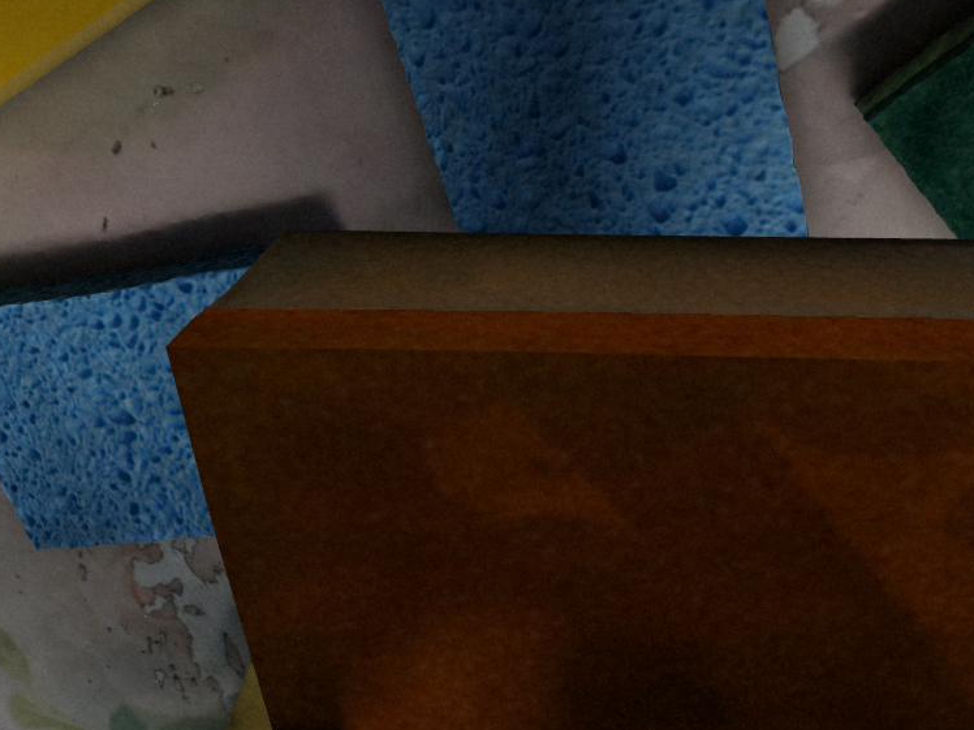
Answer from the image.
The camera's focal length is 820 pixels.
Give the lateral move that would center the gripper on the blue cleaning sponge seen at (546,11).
Roughly 19 mm to the left.
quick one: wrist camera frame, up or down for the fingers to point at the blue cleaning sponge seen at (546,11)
Up in the wrist-cam view.
